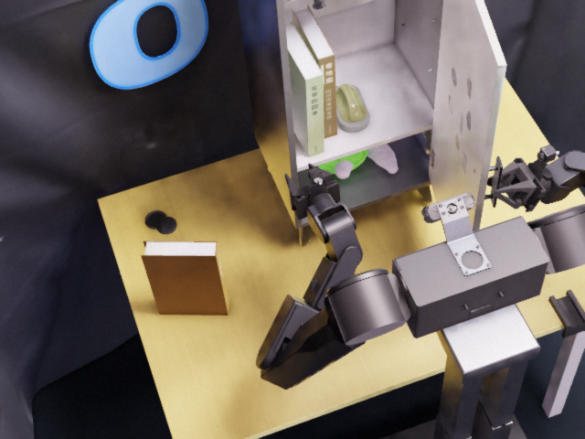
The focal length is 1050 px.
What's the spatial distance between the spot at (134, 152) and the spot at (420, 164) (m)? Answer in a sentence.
The Euclidean distance from the spot at (134, 152) to the spot at (420, 164) measures 0.76 m.
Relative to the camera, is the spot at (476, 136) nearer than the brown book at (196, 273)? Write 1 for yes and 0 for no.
1
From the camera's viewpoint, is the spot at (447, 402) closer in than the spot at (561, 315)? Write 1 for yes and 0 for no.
1
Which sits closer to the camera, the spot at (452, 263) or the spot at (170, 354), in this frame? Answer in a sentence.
The spot at (452, 263) and the spot at (170, 354) differ in depth, and the closer of them is the spot at (452, 263).
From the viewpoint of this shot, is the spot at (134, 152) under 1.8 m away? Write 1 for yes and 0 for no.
0
